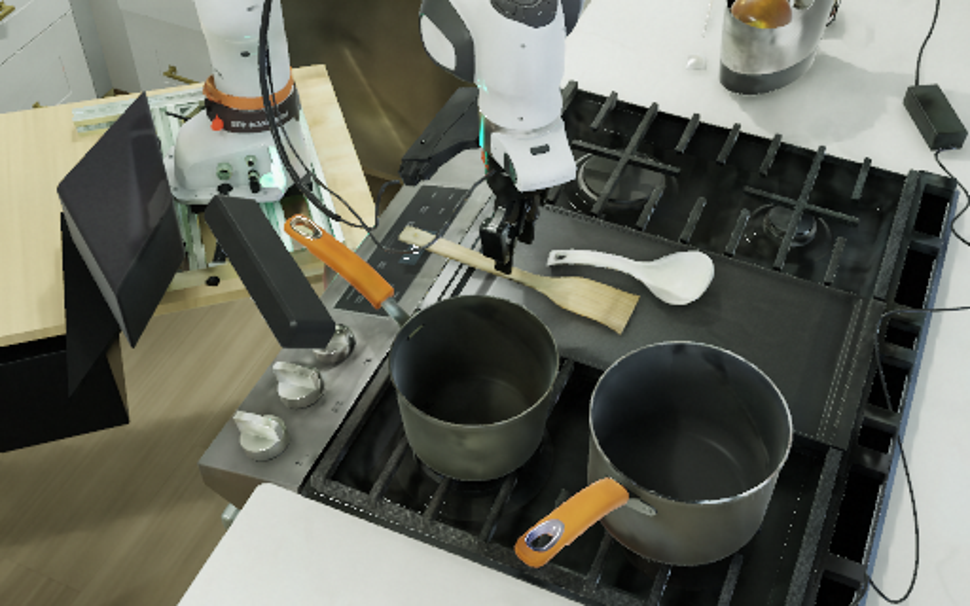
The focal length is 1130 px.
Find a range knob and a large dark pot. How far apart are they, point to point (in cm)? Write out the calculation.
Range knob: at (304, 391), depth: about 125.0 cm
Large dark pot: at (648, 476), depth: about 115.7 cm
Offset across the image: about 37.7 cm
Depth offset = 125.0 - 115.7 = 9.3 cm
Straight-line distance = sqrt(offset across the image^2 + depth offset^2) = sqrt(37.7^2 + 9.3^2) = 38.8 cm
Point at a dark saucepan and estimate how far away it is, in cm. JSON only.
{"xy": [487, 413], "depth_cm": 121.0}
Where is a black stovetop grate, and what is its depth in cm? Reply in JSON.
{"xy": [823, 213], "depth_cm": 143.5}
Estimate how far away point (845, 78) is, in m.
1.686
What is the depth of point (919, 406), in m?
1.267
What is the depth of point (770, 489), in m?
1.038
